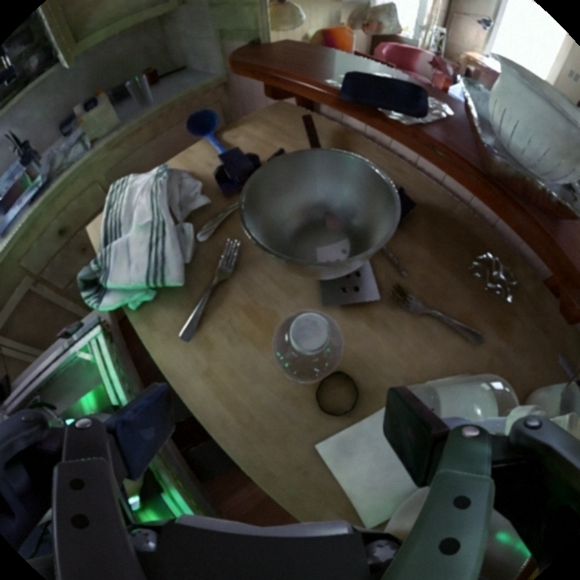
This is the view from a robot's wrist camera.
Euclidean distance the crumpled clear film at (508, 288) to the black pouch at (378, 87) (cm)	44.9
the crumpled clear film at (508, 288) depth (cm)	38.3
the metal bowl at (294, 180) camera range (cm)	40.9
